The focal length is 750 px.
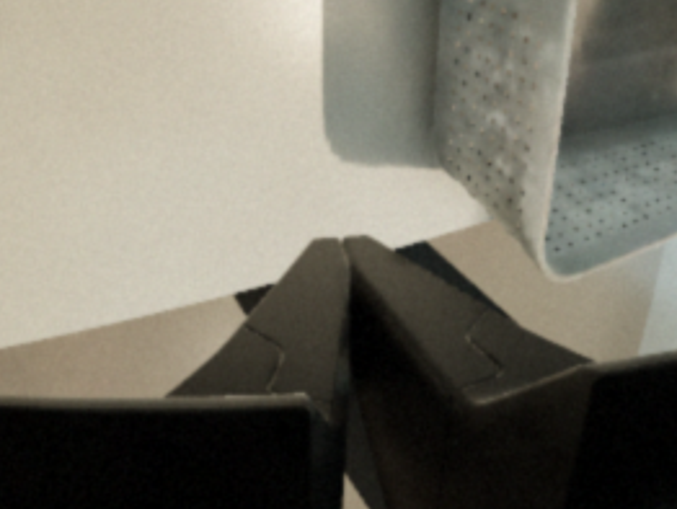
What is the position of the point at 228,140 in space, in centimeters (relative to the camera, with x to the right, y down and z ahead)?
(-2.9, -3.0, 19.4)

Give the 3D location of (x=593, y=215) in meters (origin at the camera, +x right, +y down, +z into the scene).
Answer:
(0.075, -0.010, 0.213)

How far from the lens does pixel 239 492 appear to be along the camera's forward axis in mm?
39

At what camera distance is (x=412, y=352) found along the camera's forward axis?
0.073 metres

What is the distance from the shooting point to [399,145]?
220mm

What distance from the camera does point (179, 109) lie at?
0.600ft

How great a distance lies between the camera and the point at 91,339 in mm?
1107

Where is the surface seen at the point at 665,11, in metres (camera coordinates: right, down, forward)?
(0.120, -0.083, 0.242)

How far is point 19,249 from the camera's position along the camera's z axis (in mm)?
182

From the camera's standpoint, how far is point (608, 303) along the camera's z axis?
1.685 meters

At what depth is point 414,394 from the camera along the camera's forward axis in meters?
0.073

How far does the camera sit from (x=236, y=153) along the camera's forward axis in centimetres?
19.7
